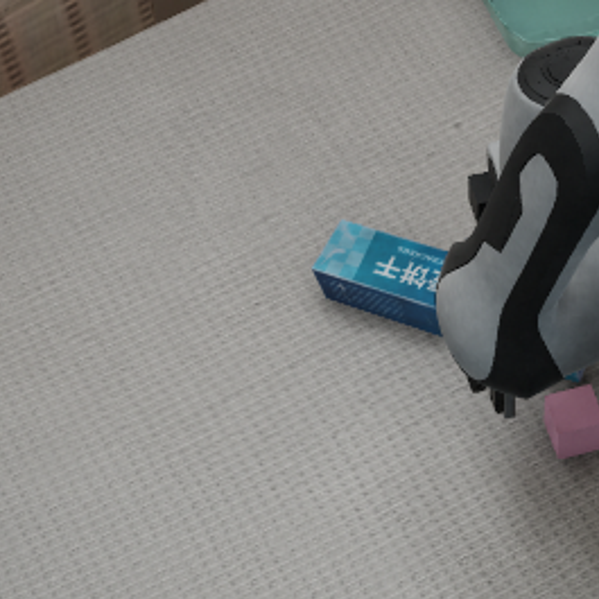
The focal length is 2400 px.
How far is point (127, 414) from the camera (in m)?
1.781
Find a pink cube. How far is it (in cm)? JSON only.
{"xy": [566, 430], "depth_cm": 169.1}
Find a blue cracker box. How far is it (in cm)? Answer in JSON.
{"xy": [376, 261], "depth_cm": 178.0}
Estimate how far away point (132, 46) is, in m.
1.982
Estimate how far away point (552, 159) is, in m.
1.230
